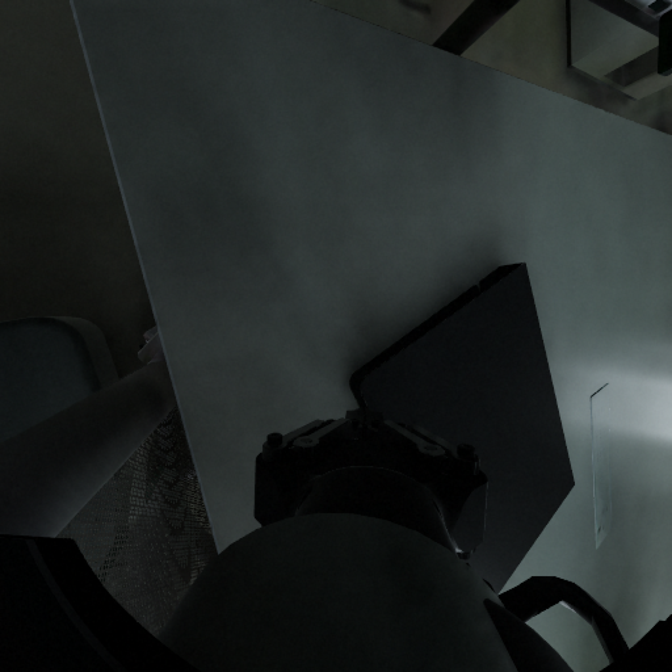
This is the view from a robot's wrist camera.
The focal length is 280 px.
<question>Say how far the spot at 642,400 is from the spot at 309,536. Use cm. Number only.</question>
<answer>89.2</answer>
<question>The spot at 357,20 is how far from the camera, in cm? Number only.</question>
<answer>21.9</answer>
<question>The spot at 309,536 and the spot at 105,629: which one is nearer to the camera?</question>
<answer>spot at 105,629</answer>
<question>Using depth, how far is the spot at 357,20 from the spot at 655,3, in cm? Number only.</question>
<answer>19.2</answer>
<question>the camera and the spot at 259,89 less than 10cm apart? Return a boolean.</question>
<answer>False</answer>
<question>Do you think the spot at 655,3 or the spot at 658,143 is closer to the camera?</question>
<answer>spot at 655,3</answer>
